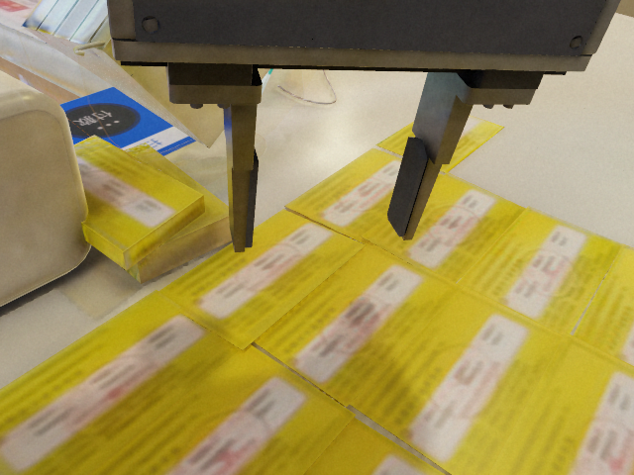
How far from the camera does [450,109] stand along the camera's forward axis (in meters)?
0.203

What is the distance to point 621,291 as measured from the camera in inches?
10.94

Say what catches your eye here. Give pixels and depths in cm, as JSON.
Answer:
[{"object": "yellow coupon", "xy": [477, 404], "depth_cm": 22.1}]

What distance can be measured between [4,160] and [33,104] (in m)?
0.024

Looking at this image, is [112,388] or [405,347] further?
[405,347]

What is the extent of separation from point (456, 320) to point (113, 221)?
160 millimetres

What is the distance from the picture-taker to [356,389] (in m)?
0.224

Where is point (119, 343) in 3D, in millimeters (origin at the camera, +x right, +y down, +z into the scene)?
(-80, 43, 238)

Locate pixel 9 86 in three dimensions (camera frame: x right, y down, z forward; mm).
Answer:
(-118, -58, 225)

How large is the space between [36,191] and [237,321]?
0.097 metres

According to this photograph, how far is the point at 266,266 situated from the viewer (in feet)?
0.919

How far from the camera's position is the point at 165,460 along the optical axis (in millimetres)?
197

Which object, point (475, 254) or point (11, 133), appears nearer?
point (11, 133)

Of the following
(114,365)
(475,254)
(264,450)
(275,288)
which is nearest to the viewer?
(264,450)

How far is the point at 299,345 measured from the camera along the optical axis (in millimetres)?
241

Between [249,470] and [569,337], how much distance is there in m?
0.147

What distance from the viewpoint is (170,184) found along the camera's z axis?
11.36 inches

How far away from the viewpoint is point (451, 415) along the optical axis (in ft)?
0.711
